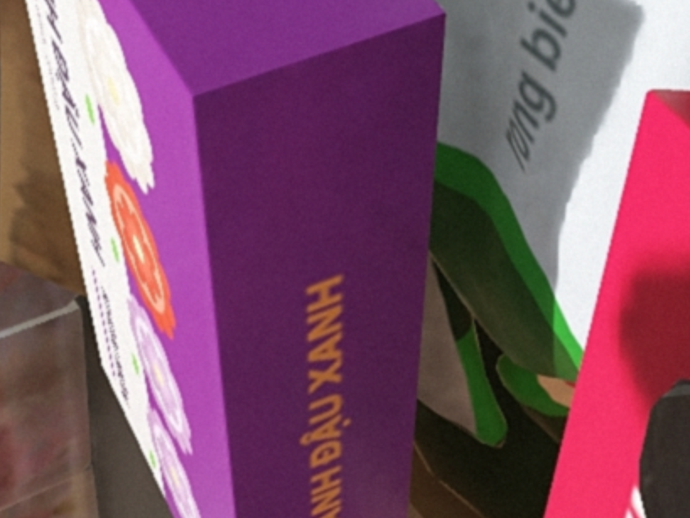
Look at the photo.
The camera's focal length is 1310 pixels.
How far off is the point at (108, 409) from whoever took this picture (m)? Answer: 0.727 m
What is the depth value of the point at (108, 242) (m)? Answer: 0.365 m
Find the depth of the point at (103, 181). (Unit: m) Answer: 0.338 m
